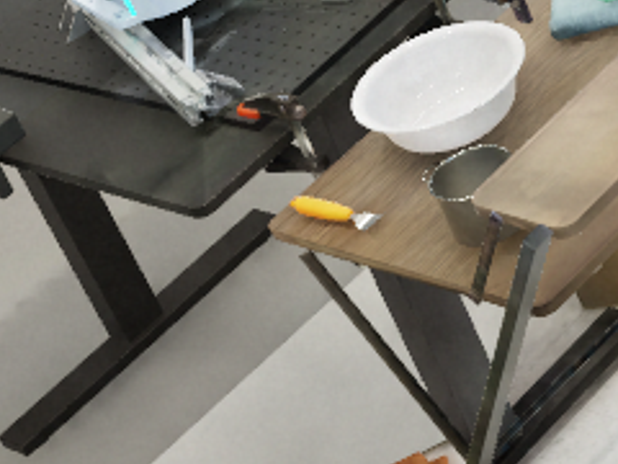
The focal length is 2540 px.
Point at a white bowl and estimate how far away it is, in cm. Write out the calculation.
Pixel: (451, 101)
Edges: (366, 128), (524, 49)
Span in the image = √((524 − 366)² + (128 − 49)²) = 177 px
Physical span ≈ 20.1 cm
Depth = focal length × physical span / span in the image = 2540 × 20.1 / 177 = 288.4 cm
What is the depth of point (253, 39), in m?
3.170
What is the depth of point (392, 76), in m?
2.959
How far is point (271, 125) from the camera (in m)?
3.007
